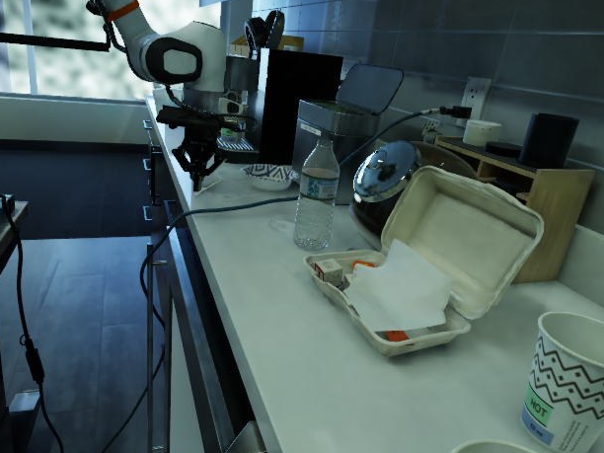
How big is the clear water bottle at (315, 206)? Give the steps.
Physical size ≈ 19.6 cm
Opposite edges: (309, 250), (325, 139)
Apparent size = √((325 - 309)² + (250 - 139)²) = 112 px
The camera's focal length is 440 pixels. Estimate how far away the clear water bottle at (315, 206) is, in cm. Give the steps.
Distance = focal length · physical size / apparent size = 440 · 19.6 / 112 = 77.0 cm
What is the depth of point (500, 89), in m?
0.92
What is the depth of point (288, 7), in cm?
207.2
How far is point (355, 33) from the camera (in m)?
1.48
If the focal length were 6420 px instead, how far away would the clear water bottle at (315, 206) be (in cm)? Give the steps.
Distance = focal length · physical size / apparent size = 6420 · 19.6 / 112 = 1123.5 cm
